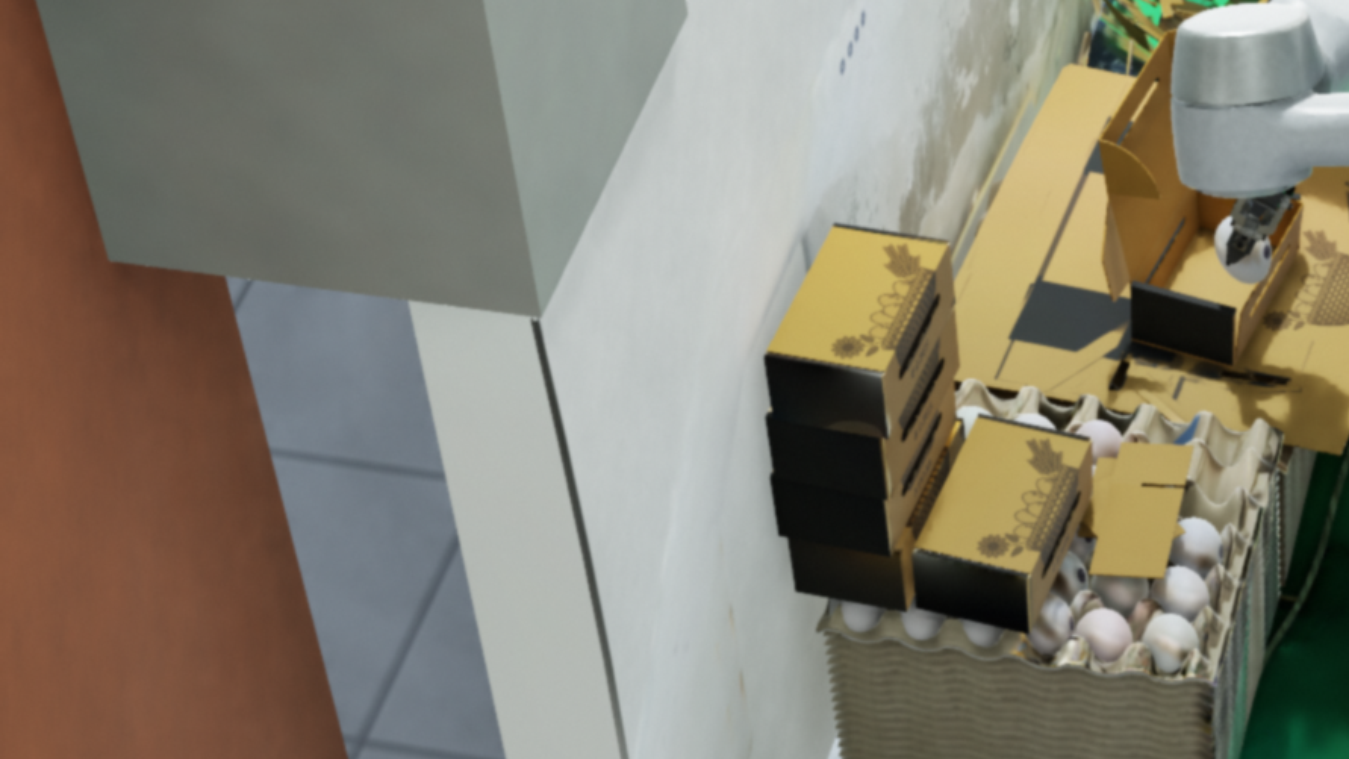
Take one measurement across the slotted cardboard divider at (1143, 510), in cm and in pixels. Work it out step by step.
True size ≈ 5.7 cm
Edge pixels: (1107, 502), (1177, 518)
Size in pixels = sqrt((1177 - 1107)^2 + (518 - 502)^2) = 72 px
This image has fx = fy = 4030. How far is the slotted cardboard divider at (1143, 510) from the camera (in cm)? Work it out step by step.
Distance = focal length * true size / size in pixels = 4030 * 5.7 / 72 = 319.0 cm
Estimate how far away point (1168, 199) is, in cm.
330.0
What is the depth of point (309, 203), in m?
2.417
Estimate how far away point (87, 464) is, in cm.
243.6
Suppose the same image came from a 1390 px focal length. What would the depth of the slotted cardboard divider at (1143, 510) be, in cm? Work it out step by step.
Distance = focal length * true size / size in pixels = 1390 * 5.7 / 72 = 110.0 cm
